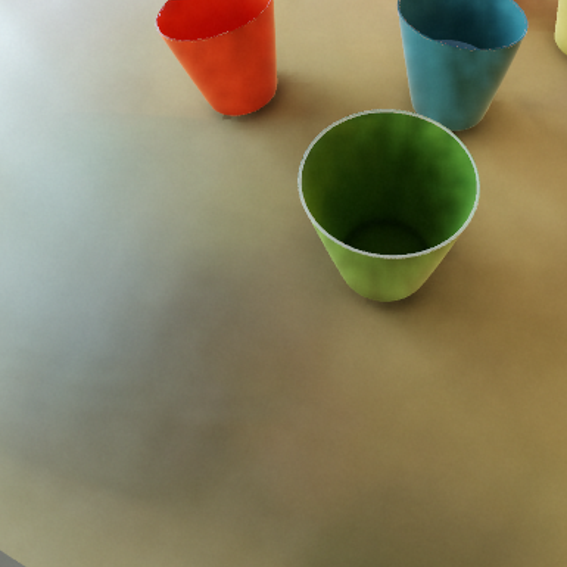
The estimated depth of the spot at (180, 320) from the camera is 10.9 inches.
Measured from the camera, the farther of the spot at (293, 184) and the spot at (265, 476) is the spot at (293, 184).
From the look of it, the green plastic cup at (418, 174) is 9.2 inches from the camera.
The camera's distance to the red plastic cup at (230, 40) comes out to 10.0 inches.
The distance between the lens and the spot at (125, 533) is 9.2 inches.
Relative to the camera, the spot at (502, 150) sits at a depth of 11.2 inches.
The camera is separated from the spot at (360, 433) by 9.2 inches.
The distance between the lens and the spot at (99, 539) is 9.2 inches.
